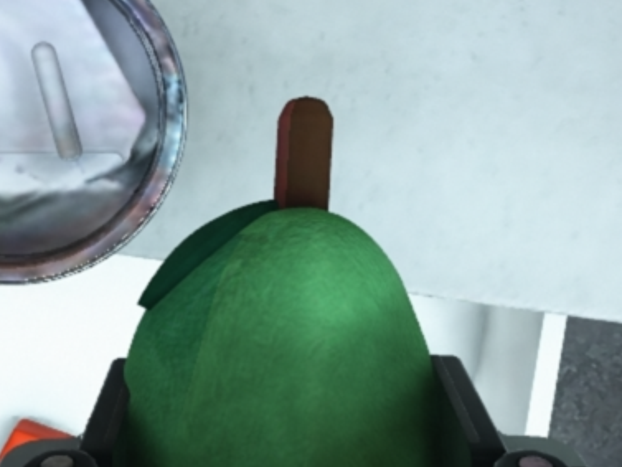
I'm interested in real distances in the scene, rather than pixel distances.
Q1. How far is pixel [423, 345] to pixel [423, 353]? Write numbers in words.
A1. Two millimetres

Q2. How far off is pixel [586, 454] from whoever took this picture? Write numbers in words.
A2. One thousand three hundred forty-four millimetres

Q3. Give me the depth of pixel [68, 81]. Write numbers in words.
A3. Two hundred three millimetres

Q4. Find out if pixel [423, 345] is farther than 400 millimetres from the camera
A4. No

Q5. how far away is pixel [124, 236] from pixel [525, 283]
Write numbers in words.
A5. Two hundred thirty-nine millimetres

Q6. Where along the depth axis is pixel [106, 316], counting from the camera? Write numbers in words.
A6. Five hundred thirty-two millimetres

